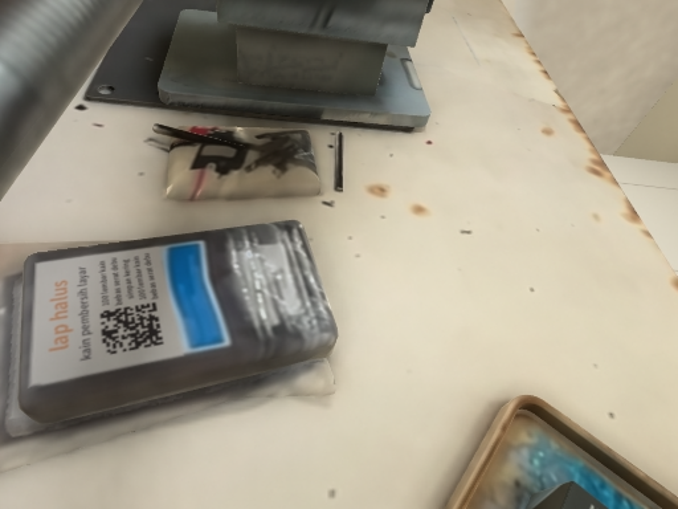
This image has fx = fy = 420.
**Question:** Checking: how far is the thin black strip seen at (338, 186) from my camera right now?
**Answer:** 22.2 cm.

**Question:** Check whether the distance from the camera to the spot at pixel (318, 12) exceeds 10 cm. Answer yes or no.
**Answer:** Yes.

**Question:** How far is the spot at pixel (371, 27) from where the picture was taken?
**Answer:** 21.3 cm.

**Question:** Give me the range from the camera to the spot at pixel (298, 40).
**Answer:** 23.3 cm.

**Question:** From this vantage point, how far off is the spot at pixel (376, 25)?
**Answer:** 21.3 cm.

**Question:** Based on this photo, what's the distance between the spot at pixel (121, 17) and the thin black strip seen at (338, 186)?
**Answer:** 15.2 cm.

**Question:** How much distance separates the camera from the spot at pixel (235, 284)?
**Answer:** 15.4 cm.

